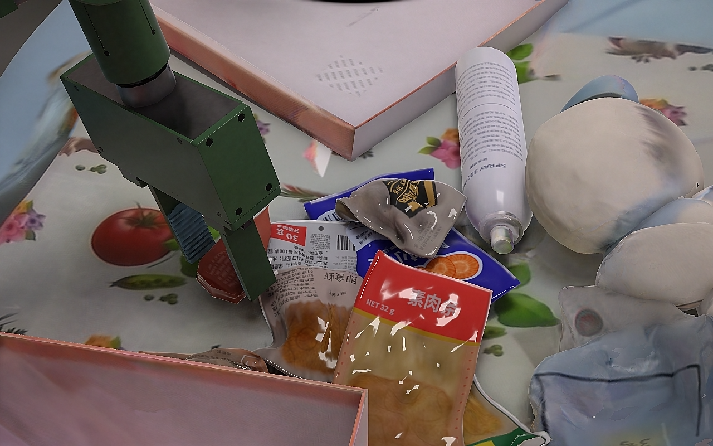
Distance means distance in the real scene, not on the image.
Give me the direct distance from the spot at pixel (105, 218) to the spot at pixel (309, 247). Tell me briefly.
Roughly 172 mm.
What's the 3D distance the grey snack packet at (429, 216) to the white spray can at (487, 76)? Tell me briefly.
I'd say 167 mm.
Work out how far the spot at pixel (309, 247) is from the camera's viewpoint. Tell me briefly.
Approximately 898 mm.
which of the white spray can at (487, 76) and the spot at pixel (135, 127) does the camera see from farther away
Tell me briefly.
The white spray can at (487, 76), I'd say.
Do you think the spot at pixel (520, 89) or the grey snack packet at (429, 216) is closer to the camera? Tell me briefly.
Pretty sure it's the grey snack packet at (429, 216).
